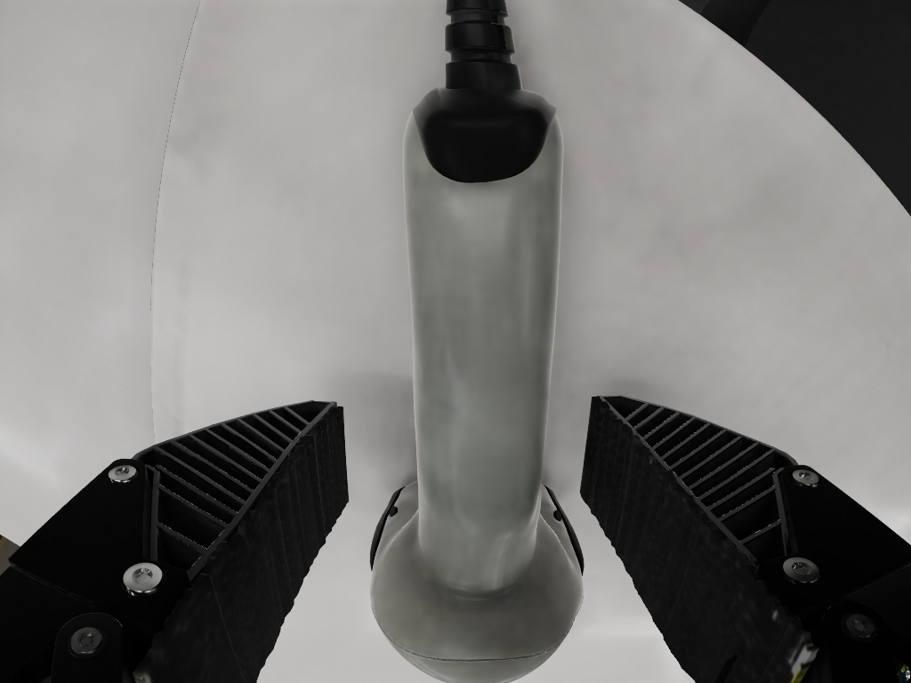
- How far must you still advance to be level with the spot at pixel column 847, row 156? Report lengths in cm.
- For the fingertips to be even with the spot at pixel column 847, row 156, the arm must advance 1.5 cm.
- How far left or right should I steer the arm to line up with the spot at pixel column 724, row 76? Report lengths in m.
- Laterally, the spot at pixel column 724, row 76 lies away from the gripper tips by 0.072 m right.
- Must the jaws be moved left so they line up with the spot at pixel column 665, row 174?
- No
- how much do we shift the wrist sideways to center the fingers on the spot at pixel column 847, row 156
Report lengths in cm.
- Lining my fingers up with the spot at pixel column 847, row 156 takes a sideways move of 12.6 cm right.
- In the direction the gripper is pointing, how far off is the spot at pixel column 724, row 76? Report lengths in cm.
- The fingertips would draw level with the spot at pixel column 724, row 76 after a forward move of 1.1 cm.
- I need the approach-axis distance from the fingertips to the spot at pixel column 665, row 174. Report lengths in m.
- Along the gripper's pointing direction, the spot at pixel column 665, row 174 lies ahead of the fingertips by 0.021 m.
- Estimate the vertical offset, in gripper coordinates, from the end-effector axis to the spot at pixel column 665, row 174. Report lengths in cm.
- In the gripper's frame, the vertical correction needed to align with the spot at pixel column 665, row 174 is 6.7 cm up.
